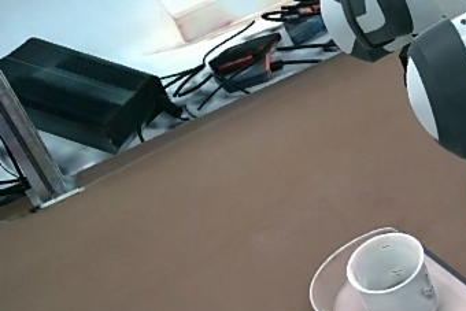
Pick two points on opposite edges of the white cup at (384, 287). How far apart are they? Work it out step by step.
True size ≈ 8.7 cm
Edge pixels: (362, 300), (426, 266)
Apparent size = √((426 − 362)² + (300 − 266)²) = 72 px
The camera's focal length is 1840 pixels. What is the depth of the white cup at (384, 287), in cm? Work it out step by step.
Distance = focal length × true size ÷ apparent size = 1840 × 8.7 ÷ 72 = 222.3 cm
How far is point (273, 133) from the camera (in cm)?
254.8
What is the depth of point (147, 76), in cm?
264.9
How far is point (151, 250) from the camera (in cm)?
246.3
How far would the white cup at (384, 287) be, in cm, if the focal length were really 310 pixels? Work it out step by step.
Distance = focal length × true size ÷ apparent size = 310 × 8.7 ÷ 72 = 37.5 cm
